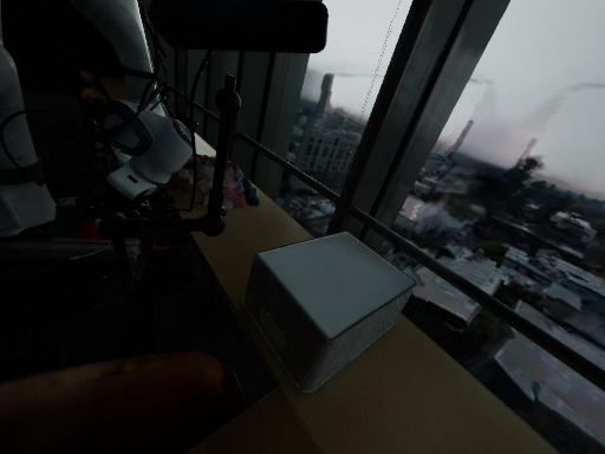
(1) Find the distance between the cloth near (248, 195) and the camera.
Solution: Around 111.9 cm.
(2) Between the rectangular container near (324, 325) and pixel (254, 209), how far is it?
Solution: Around 74.4 cm.
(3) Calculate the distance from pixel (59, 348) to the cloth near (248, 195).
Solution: Around 99.2 cm.
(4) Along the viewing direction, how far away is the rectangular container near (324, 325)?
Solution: Around 44.6 cm.
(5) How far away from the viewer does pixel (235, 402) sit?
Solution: Around 46.5 cm.
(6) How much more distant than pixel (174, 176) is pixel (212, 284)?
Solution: Around 45.9 cm.
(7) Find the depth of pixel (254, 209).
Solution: Around 109.2 cm.
